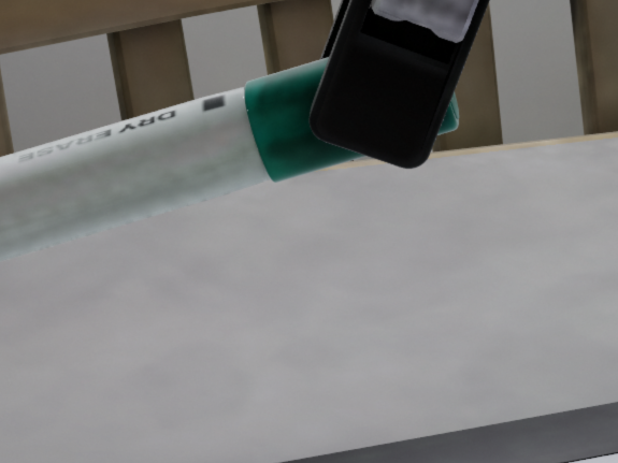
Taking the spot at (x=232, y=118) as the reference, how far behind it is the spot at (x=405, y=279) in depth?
28.4 cm

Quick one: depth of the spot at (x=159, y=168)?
45.0 cm

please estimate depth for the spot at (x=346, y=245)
75.6 cm

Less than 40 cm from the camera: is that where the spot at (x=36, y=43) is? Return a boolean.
false

